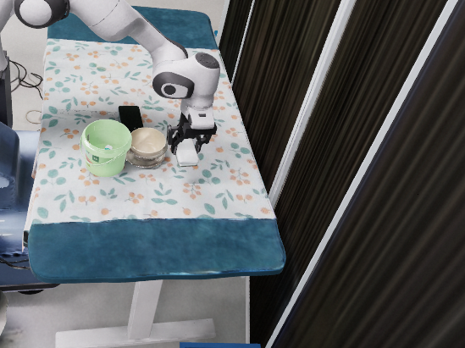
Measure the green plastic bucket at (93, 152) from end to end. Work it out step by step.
Real size ≈ 17.4 cm
Edges: (94, 174), (113, 120)
Apparent size = √((113 - 94)² + (174 - 120)²) = 57 px
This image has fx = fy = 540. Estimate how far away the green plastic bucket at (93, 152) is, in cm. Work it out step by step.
Distance from the camera = focal length · real size / apparent size = 540 · 17.4 / 57 = 164.8 cm
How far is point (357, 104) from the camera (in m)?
1.327
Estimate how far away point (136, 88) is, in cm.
200.3
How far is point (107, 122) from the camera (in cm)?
166.8
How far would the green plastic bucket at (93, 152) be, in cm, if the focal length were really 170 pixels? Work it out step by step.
Distance from the camera = focal length · real size / apparent size = 170 · 17.4 / 57 = 51.9 cm
